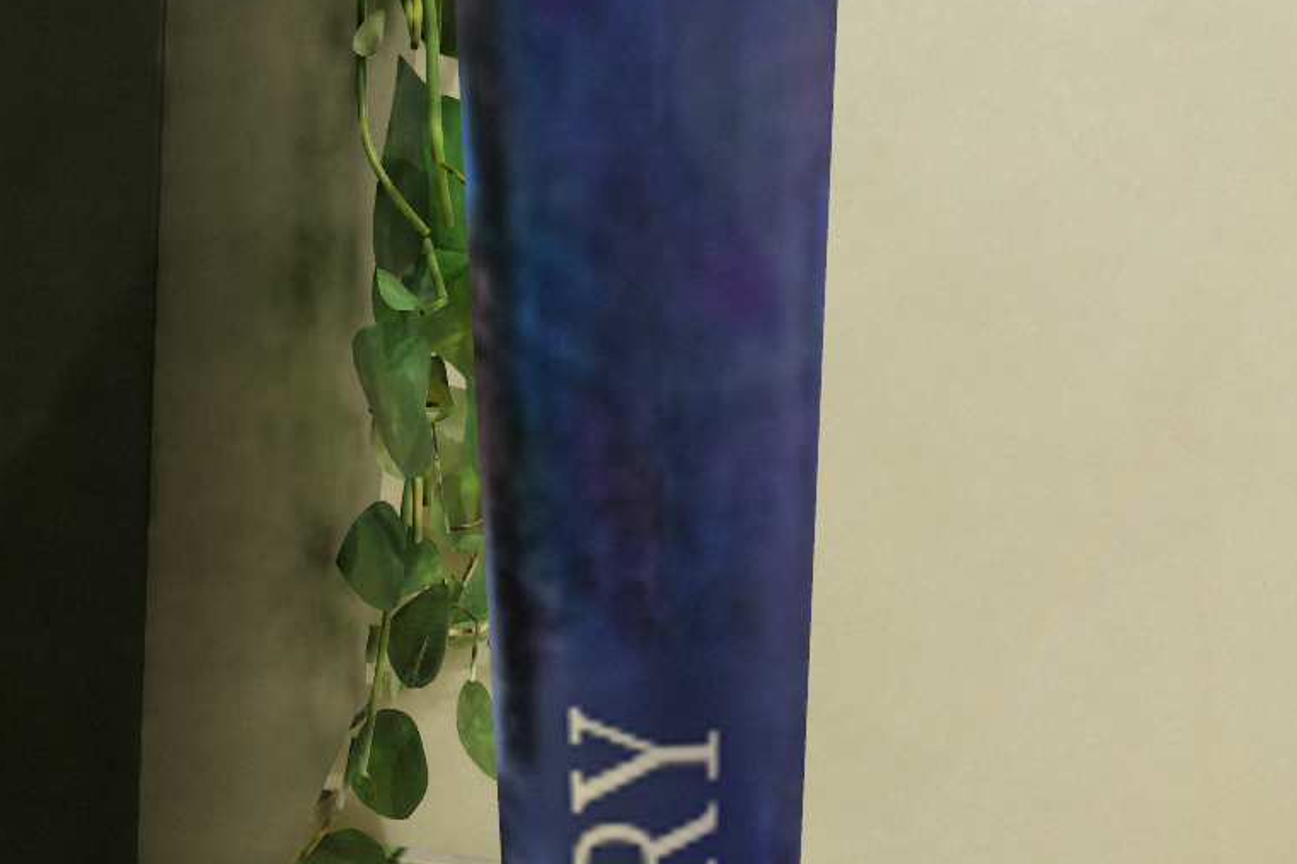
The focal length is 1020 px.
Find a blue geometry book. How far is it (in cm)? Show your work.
Pixel: (633, 764)
Edge pixels: (482, 526), (814, 526)
Size in pixels = 814 - 482 = 332 px
Real size ≈ 2.8 cm
Distance from the camera = focal length × real size / size in pixels = 1020 × 2.8 / 332 = 8.6 cm
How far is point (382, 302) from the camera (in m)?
0.470
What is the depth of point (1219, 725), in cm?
65.2
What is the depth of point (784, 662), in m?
0.089
